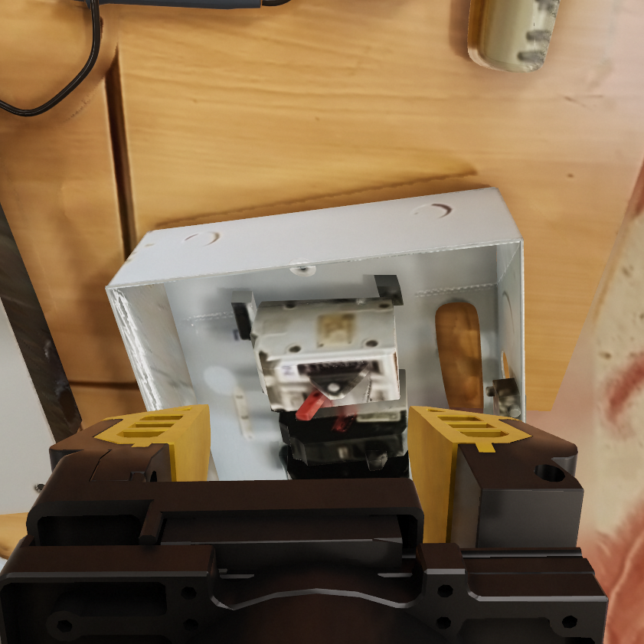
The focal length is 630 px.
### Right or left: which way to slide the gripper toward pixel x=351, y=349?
Right.

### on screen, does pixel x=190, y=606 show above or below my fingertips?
Below.

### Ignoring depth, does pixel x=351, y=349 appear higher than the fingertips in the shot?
Yes.

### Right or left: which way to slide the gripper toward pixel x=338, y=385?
Right.

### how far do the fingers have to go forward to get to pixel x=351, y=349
14.4 cm.

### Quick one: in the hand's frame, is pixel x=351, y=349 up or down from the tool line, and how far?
3.6 cm down.

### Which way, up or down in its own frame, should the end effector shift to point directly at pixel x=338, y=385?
Down.

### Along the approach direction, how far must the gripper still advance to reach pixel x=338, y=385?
12.5 cm.

